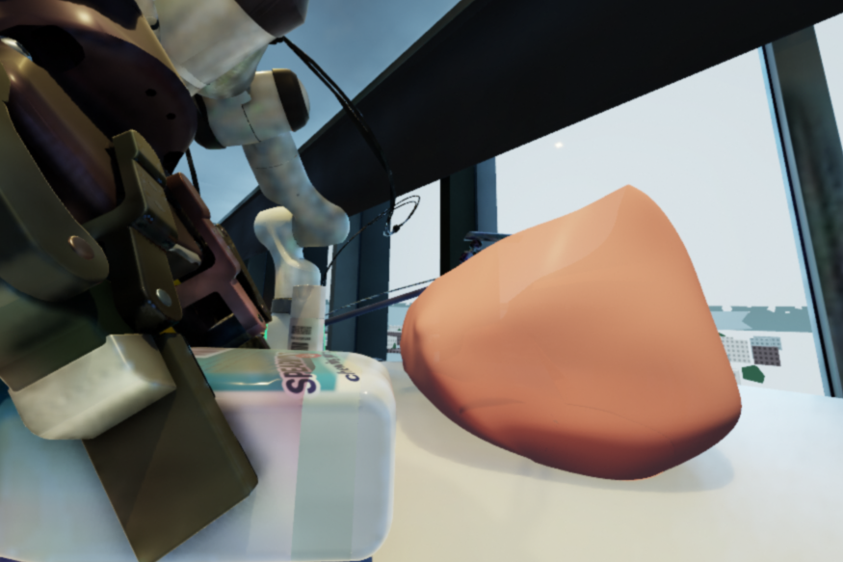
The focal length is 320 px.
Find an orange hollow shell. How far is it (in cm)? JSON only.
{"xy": [533, 324], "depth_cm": 17.5}
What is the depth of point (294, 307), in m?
0.427
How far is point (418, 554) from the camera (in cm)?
10.7
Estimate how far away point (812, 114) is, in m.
0.669
